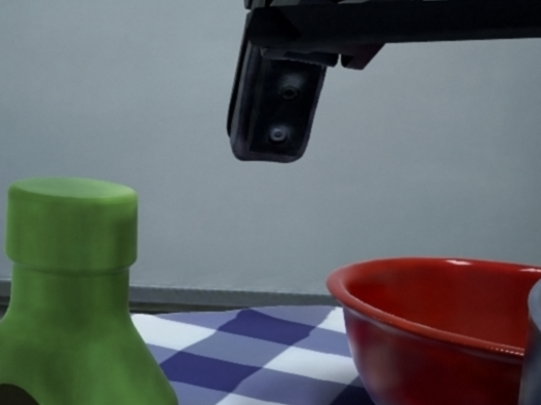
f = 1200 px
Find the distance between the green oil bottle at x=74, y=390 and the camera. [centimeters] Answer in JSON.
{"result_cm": 21.3}
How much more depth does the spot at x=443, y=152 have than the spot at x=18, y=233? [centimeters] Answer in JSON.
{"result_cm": 123.6}
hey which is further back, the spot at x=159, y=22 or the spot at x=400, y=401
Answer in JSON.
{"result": "spot at x=159, y=22"}
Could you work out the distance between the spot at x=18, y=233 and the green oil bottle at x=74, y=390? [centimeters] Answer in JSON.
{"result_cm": 3.0}
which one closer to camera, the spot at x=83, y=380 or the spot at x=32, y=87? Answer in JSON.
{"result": "spot at x=83, y=380"}
